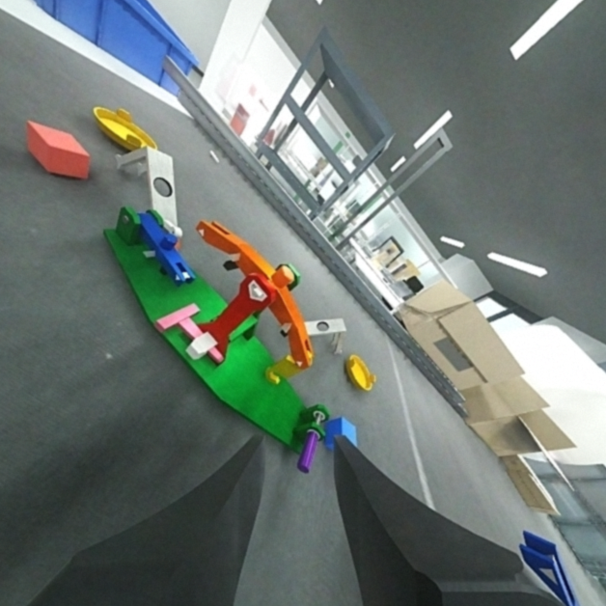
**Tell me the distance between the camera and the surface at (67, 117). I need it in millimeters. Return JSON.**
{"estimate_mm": 294}

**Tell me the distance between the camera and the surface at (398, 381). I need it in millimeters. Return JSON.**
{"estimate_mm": 671}

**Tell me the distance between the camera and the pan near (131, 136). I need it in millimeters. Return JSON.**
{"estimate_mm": 321}

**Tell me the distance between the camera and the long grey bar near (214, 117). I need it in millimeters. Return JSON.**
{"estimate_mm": 689}

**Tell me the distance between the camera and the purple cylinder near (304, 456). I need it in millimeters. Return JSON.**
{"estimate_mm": 202}

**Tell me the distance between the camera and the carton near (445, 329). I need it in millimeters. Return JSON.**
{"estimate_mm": 865}

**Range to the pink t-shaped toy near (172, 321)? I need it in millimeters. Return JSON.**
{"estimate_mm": 189}

